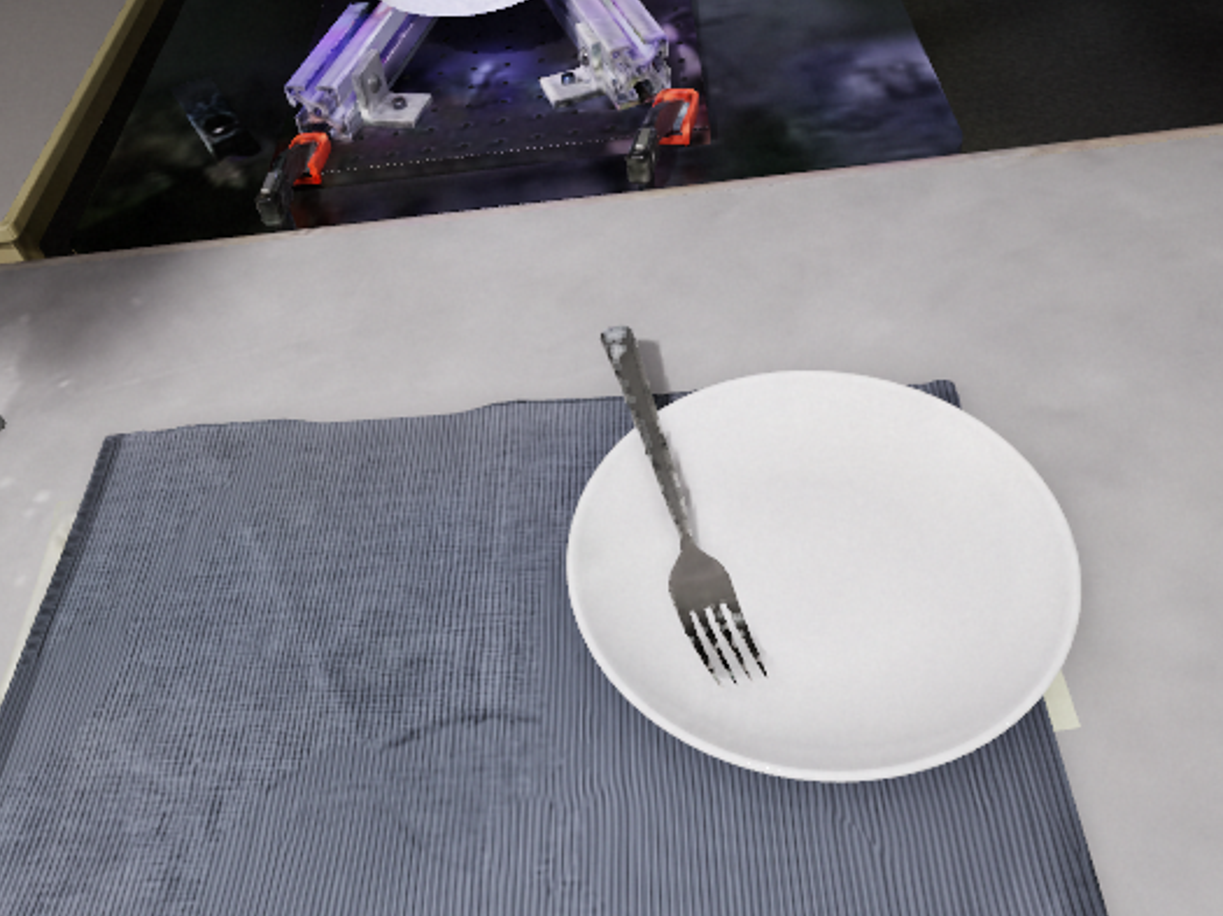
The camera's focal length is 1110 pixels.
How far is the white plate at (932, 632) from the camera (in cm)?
42.3
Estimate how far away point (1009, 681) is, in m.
0.40
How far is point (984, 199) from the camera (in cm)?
61.3
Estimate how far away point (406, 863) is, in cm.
40.5
